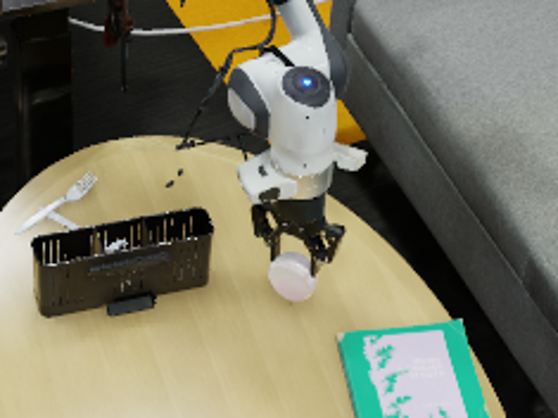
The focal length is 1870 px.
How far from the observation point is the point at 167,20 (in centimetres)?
406.6

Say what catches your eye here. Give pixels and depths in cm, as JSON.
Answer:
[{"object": "green notebook", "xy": [426, 404], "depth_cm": 267.7}, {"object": "black container", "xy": [100, 271], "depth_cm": 270.4}]

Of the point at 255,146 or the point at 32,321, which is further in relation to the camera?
the point at 255,146

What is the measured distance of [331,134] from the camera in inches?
100.06

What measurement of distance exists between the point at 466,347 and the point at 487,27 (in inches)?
35.41

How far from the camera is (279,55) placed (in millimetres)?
2590

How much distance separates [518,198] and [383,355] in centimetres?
55.7

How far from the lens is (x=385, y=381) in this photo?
106.26 inches

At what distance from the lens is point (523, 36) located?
11.317 ft

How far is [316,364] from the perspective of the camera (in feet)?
8.96

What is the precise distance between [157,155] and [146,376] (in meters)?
0.44

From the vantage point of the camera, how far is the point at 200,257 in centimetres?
276.5

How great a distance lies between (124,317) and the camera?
276.5 cm

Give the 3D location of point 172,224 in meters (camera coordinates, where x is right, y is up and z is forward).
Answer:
(-0.157, -0.023, 2.779)

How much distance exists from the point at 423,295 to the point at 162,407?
0.45 m

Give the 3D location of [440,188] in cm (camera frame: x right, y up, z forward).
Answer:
(29.1, 3.6, 337.0)
